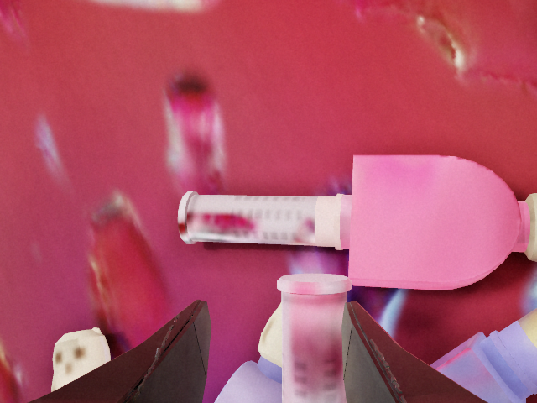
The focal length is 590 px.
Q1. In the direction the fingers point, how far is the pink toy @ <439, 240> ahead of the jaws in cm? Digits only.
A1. 6.3

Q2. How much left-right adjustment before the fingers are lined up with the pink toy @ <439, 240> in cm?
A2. right by 6.0

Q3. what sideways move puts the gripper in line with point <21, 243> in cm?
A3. left by 12.7

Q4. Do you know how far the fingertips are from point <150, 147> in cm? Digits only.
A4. 16.3

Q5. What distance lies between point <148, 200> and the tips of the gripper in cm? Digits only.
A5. 15.2

